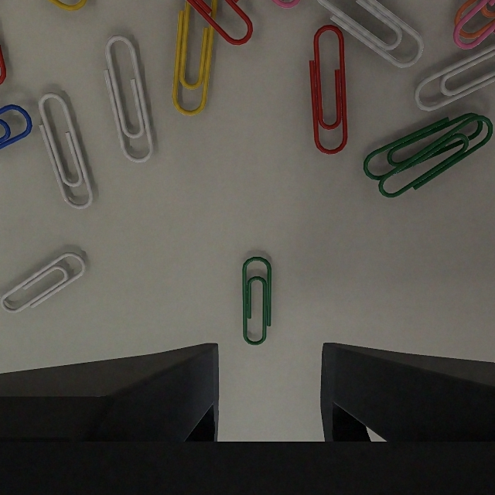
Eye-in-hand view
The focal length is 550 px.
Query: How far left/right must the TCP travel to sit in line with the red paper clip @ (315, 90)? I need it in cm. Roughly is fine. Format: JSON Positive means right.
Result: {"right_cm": 1}
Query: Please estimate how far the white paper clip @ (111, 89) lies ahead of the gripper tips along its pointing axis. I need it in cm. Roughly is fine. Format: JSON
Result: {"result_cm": 2}
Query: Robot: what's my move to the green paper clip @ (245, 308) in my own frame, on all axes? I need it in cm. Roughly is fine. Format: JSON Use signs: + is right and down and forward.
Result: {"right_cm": 0, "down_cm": 0, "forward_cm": 3}
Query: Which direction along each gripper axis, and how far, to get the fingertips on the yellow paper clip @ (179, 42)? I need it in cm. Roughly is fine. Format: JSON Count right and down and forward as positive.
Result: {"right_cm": -2, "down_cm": -7, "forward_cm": 2}
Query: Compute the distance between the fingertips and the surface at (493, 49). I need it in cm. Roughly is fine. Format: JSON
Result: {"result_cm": 8}
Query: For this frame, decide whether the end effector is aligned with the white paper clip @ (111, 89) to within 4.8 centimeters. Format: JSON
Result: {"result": false}
